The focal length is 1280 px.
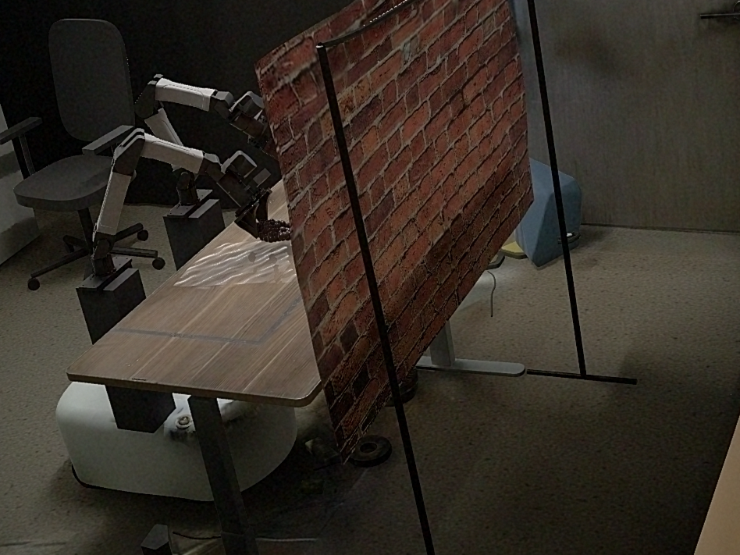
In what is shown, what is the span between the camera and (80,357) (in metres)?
3.458

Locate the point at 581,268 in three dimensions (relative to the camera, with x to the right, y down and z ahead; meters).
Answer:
(0.871, -0.035, 5.254)

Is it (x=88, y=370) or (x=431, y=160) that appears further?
(x=431, y=160)

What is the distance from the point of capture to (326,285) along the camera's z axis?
3.163m

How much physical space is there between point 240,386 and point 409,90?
3.098 feet

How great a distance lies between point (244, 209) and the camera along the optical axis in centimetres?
383.8

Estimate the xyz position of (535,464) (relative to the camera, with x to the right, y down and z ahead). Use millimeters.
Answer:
(539, 608, 4146)

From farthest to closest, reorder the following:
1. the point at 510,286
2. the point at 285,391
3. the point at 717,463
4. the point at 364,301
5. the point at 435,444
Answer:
1. the point at 510,286
2. the point at 435,444
3. the point at 717,463
4. the point at 364,301
5. the point at 285,391

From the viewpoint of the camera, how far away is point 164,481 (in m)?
4.193

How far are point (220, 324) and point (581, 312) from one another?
74.73 inches

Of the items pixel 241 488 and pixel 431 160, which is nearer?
pixel 431 160

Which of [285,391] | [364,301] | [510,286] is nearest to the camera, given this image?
[285,391]

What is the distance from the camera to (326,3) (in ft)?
18.139

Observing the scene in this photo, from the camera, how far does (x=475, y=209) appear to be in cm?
398.5

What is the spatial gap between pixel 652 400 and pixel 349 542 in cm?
117.6

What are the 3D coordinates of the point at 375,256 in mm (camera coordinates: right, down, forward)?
(16, -56, 3387)

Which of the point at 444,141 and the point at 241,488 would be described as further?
the point at 241,488

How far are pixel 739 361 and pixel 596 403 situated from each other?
1.778 ft

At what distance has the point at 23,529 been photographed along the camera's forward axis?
4.273 m

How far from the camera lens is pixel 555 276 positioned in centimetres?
523.1

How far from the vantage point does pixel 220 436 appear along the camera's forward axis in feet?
10.847

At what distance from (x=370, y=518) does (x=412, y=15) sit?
5.219 ft

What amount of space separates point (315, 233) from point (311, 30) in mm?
479
